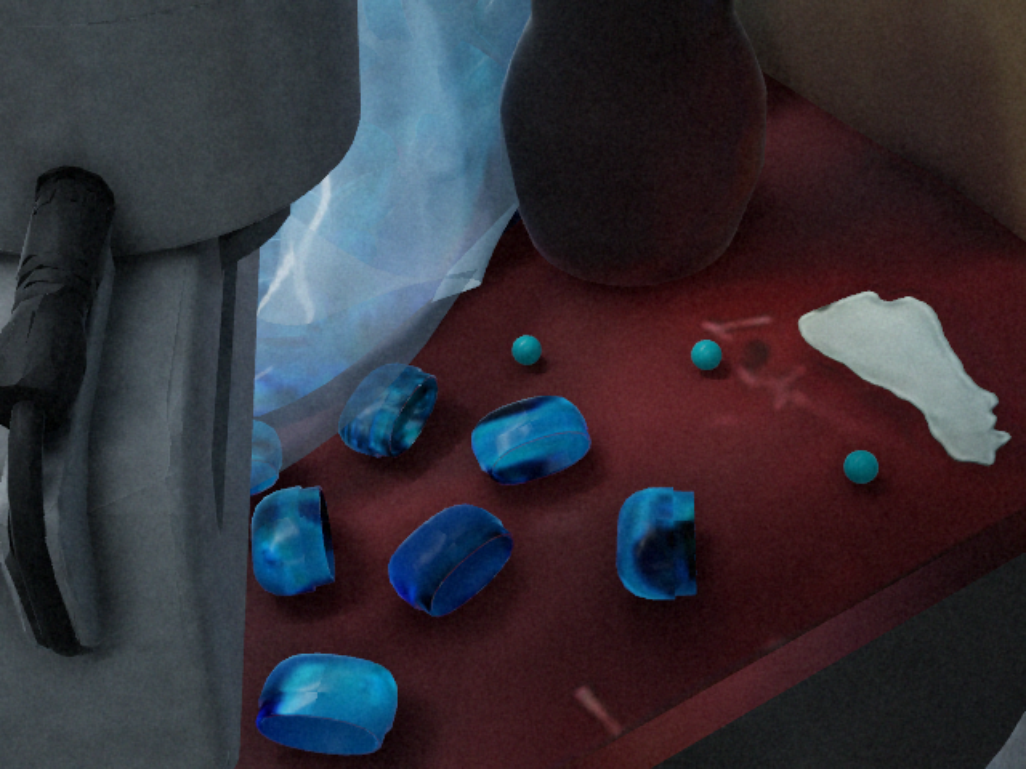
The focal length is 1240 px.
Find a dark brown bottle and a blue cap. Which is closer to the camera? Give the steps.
Dark brown bottle: at (627, 205), depth ≈ 42.0 cm
Blue cap: at (664, 559), depth ≈ 34.5 cm
Depths: 34.5 < 42.0
Answer: blue cap
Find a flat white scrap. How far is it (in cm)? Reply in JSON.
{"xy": [904, 329], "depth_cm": 42.9}
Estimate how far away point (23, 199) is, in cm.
18.5
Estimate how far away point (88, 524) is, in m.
0.166
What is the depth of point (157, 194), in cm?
18.9
